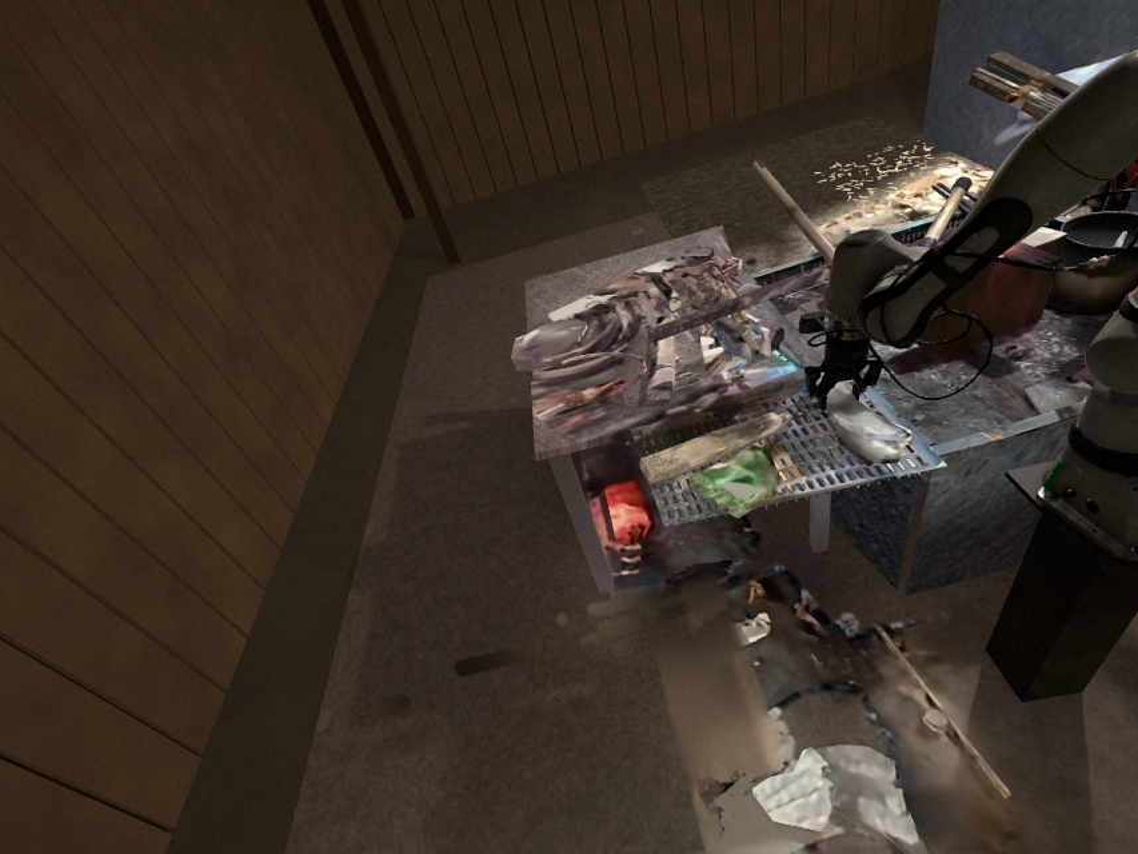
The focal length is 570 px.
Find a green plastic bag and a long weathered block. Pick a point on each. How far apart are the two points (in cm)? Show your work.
Green plastic bag: at (747, 473), depth ~ 112.3 cm
Long weathered block: at (697, 447), depth ~ 119.2 cm
Difference in the image plane ~ 9.5 cm
Depth difference = 119.2 - 112.3 = 6.9 cm
Distance = sqrt(difference in the image plane**2 + depth difference**2) = sqrt(9.5**2 + 6.9**2) = 11.7 cm
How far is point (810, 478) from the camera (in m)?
1.110
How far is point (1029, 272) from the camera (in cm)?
147.2
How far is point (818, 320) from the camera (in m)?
1.105
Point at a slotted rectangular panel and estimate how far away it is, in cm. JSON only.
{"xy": [799, 463], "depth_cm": 114.4}
